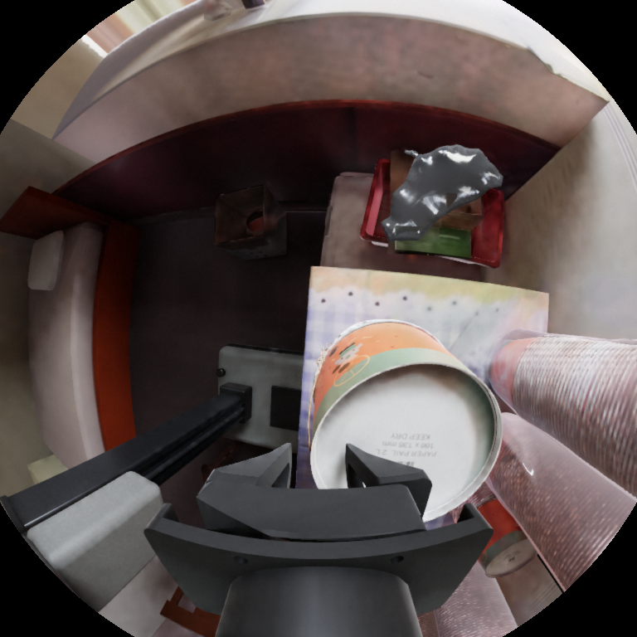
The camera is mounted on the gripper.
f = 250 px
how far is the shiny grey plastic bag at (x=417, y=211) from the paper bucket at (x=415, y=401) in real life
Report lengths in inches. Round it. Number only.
24

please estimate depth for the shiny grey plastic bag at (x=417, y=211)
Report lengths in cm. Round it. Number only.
60

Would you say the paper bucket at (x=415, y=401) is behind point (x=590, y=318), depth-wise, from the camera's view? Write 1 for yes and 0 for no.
0

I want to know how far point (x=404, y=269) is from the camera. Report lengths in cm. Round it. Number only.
84

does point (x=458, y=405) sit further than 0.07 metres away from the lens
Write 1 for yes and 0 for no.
1

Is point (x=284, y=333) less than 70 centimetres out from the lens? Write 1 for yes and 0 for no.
0

